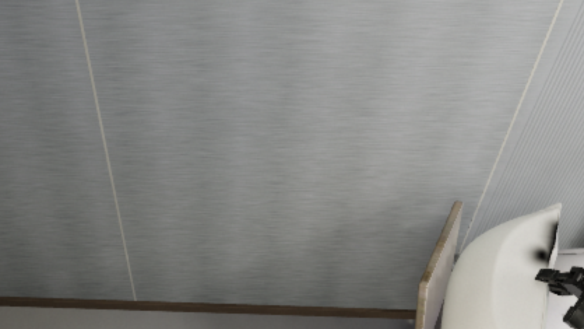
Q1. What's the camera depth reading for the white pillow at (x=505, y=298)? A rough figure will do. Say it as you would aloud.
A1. Two hundred five centimetres

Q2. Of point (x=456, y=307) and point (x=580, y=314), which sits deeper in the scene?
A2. Point (x=456, y=307)

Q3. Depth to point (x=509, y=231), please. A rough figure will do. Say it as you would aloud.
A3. Two hundred twenty-four centimetres

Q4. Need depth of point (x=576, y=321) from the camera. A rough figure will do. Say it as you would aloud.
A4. One hundred eighty-six centimetres

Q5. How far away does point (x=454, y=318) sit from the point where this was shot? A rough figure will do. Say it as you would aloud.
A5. Two hundred fourteen centimetres

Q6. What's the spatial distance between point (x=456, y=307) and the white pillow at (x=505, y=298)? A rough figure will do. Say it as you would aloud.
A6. Seventeen centimetres

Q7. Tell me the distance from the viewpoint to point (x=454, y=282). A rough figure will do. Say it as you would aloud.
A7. Two hundred twenty-seven centimetres

